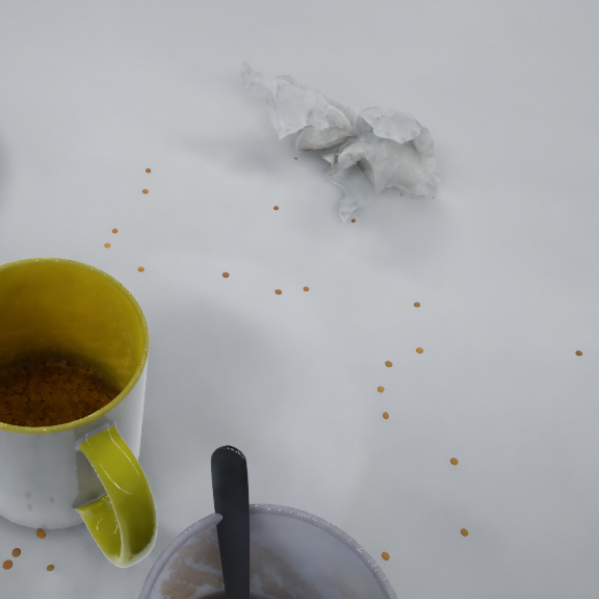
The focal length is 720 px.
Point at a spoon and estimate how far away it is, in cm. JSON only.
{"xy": [235, 573], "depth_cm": 24.8}
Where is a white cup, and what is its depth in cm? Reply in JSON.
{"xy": [49, 459], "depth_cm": 27.3}
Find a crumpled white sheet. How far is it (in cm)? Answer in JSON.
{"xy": [355, 134], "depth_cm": 50.1}
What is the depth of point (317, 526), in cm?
24.4
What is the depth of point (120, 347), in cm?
32.9
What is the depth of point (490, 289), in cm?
45.6
